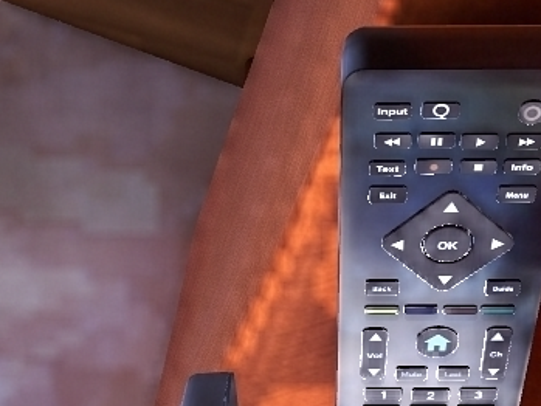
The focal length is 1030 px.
The straight-line distance between the black remote control at column 493, row 135 and the surface at column 78, row 106 is 66 cm.
Comparing how far the surface at column 78, row 106 and the black remote control at column 493, row 135 are from the camera, the nearer is the black remote control at column 493, row 135.
The surface at column 470, row 188 has a depth from the camera of 25 cm.
From the lens, the surface at column 532, row 90 is about 23 cm away.
The surface at column 242, row 332 and the surface at column 369, row 16 are 11 cm apart.
